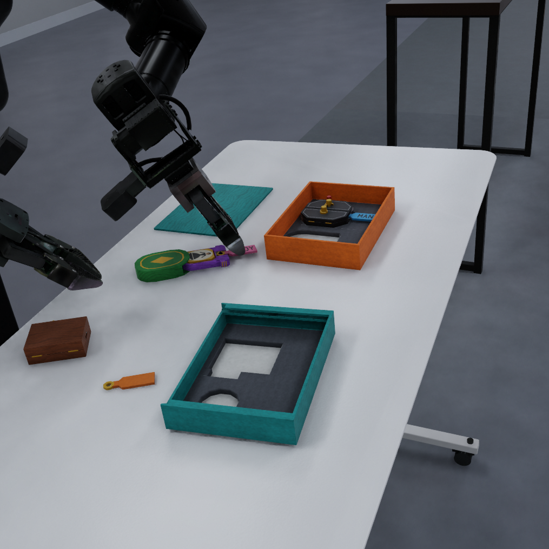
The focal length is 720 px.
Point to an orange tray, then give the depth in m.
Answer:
(355,246), 1.113 m

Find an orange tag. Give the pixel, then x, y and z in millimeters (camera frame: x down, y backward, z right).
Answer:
[150,377], at (135, -945, -162)

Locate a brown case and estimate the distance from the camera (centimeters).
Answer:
(40, 339), 100.5 centimeters

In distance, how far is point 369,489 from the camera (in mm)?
753

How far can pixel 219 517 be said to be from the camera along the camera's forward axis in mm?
741

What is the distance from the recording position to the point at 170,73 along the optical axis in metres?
1.188

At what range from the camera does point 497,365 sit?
2120 millimetres

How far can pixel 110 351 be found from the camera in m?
1.014

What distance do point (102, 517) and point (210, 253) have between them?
1.747ft

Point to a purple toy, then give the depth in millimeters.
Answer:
(225, 260), 1179 millimeters

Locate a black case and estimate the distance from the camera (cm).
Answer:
(318, 216), 125.2 cm

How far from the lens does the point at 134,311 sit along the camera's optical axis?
43.21 inches

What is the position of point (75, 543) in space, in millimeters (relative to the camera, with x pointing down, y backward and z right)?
(272, -731, -201)

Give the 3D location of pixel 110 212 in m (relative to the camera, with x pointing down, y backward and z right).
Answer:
(-0.093, -1.089, -0.248)

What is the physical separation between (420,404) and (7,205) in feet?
4.475

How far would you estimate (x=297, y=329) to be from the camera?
0.991m

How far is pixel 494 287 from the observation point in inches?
97.34

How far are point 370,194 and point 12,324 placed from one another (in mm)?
855

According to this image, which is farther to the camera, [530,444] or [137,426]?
[530,444]

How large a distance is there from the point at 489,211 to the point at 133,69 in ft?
7.170

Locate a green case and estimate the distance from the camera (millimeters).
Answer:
[151,264], 1174 millimeters

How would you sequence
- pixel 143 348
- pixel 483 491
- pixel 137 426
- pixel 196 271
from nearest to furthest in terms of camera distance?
pixel 137 426 < pixel 143 348 < pixel 196 271 < pixel 483 491

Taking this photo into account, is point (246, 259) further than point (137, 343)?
Yes
